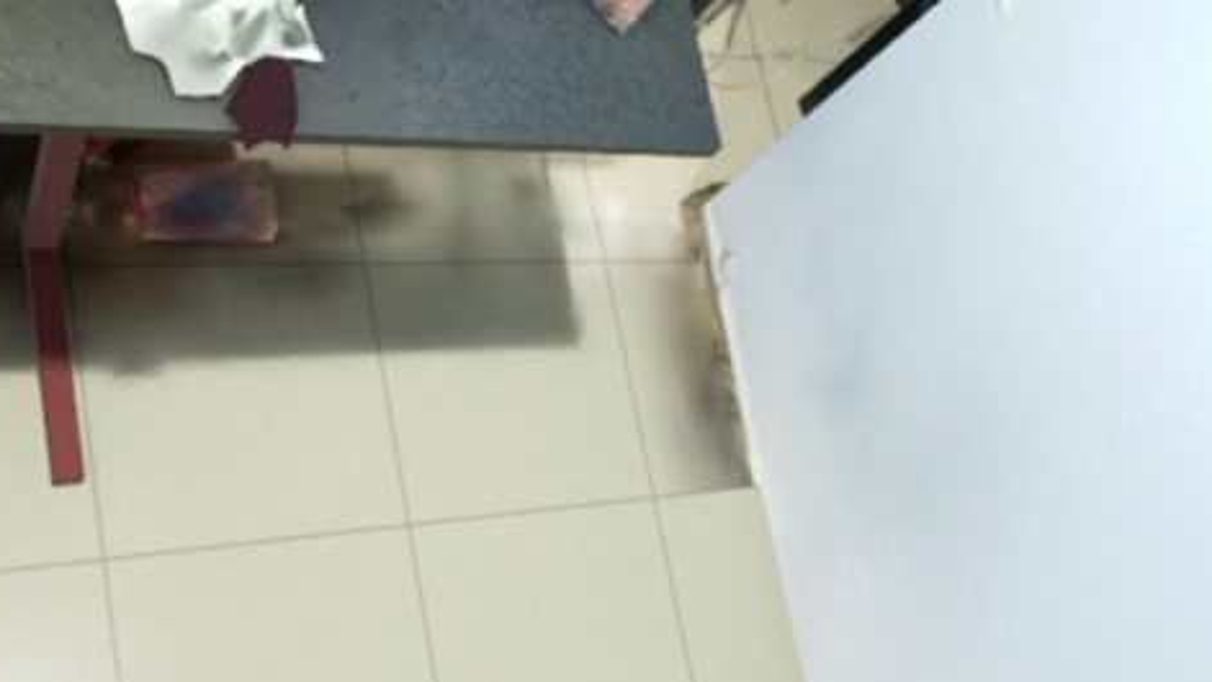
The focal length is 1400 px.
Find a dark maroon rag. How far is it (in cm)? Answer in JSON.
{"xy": [258, 119], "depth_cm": 115.0}
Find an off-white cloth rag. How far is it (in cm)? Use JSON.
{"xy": [196, 6], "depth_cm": 114.5}
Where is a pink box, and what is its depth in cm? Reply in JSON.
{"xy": [248, 189], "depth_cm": 199.4}
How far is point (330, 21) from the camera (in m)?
1.22
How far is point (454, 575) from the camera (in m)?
2.03
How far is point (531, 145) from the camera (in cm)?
129.7
